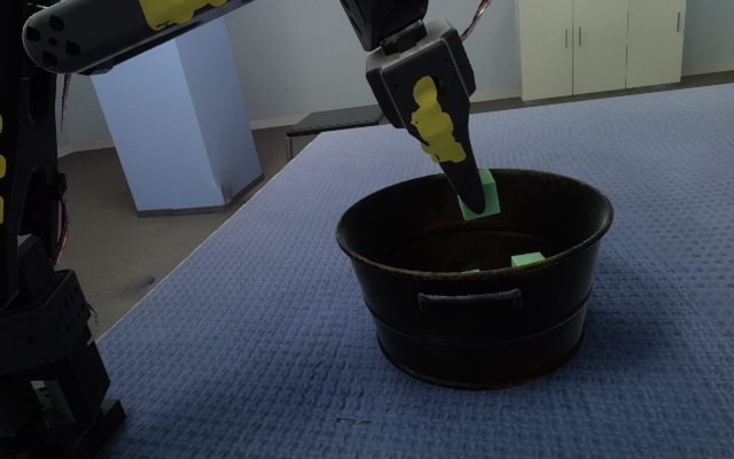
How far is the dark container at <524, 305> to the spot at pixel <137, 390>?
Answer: 26.8 centimetres
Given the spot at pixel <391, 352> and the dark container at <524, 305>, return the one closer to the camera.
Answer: The dark container at <524, 305>
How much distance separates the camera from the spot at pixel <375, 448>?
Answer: 28.1 centimetres
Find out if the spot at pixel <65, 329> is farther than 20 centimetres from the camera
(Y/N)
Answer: Y
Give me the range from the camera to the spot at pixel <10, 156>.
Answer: 21.8 centimetres
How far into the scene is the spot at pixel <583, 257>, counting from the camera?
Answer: 28.2 centimetres
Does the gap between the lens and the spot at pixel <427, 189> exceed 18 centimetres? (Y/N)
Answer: Y
